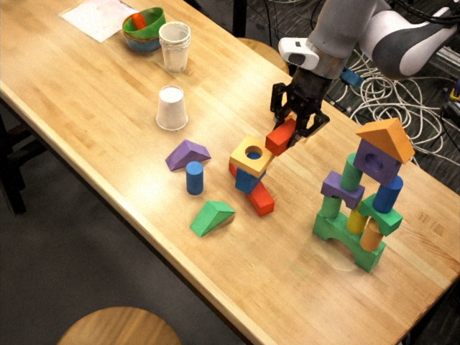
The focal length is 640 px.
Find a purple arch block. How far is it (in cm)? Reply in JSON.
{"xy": [352, 202], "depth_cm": 125.0}
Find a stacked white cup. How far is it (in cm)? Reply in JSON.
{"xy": [180, 31], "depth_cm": 166.8}
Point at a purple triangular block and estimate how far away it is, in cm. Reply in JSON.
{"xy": [196, 151], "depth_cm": 148.7}
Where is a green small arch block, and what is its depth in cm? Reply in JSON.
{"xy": [393, 223], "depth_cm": 120.5}
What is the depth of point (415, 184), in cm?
150.7
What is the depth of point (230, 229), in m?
1.406
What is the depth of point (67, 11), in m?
1.838
